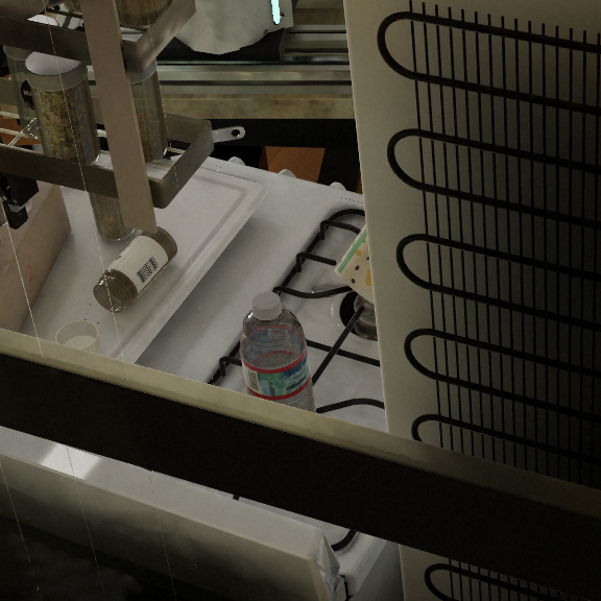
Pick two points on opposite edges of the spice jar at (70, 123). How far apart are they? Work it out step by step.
Real size ≈ 4.2 cm
Opposite edges: (38, 129), (94, 119)
Size in the image = √((94 − 38)² + (129 − 119)²) = 57 px
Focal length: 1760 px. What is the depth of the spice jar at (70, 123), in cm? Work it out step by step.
Distance from the camera = focal length × real size / size in the image = 1760 × 4.2 / 57 = 129.7 cm
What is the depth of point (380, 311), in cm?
135.8
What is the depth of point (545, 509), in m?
1.308
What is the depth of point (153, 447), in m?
1.484
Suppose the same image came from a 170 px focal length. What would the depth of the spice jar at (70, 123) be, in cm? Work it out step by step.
Distance from the camera = focal length × real size / size in the image = 170 × 4.2 / 57 = 12.5 cm
